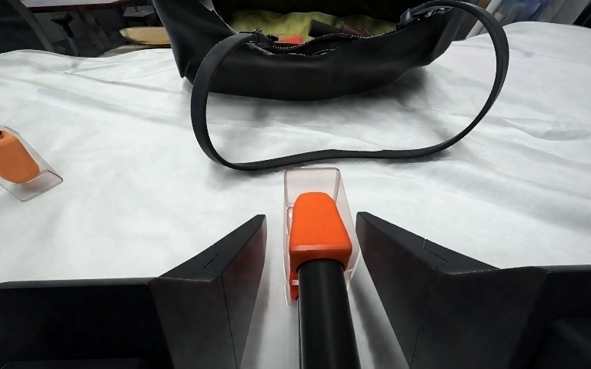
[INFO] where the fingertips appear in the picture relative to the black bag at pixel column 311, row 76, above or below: below
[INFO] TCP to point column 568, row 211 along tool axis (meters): 0.03
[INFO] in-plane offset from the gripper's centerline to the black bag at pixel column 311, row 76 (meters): right 0.01, up 0.08
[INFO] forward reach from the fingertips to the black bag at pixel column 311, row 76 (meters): 0.17
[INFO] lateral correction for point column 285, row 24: left
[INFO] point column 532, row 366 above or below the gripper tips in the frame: below
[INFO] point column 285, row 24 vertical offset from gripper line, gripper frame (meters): up 0.15
